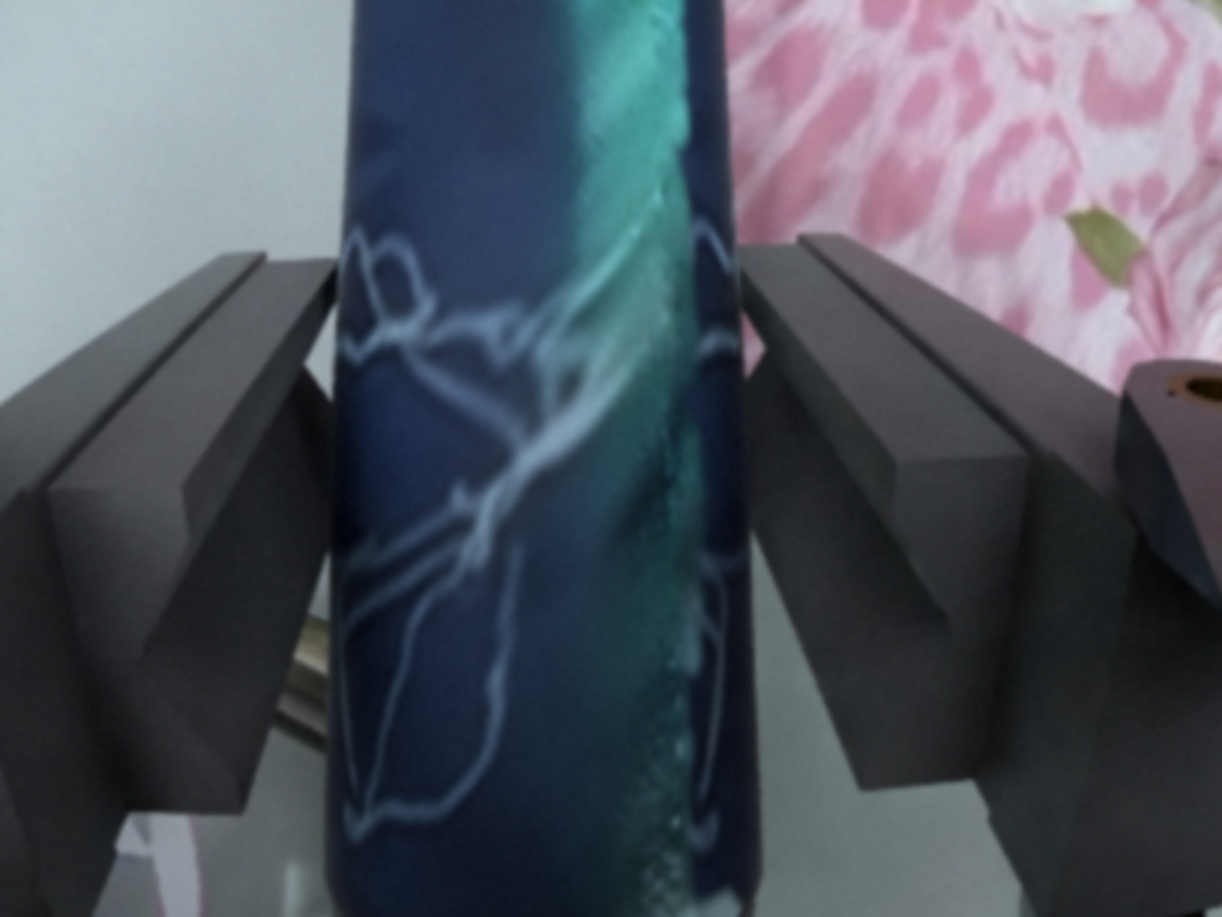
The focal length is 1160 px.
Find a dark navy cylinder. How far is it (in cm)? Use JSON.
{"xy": [600, 711], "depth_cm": 8.4}
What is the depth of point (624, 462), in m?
0.086
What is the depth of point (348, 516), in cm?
9.2
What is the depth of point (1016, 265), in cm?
20.5
